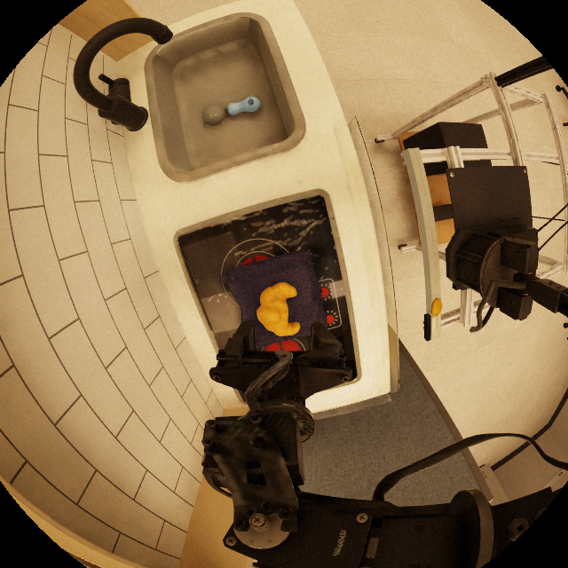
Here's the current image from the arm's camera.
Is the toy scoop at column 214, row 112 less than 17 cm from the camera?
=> No
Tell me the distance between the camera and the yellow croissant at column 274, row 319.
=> Its depth is about 24.9 cm.
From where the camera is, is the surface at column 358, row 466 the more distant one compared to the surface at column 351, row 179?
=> Yes
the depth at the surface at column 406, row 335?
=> The surface at column 406, row 335 sits about 107.0 cm away.
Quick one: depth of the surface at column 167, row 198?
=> 25.2 cm from the camera.
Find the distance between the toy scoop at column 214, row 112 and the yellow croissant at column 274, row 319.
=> That's roughly 28.4 cm.
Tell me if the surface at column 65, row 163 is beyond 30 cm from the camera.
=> No
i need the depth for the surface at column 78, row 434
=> Around 10.1 cm.
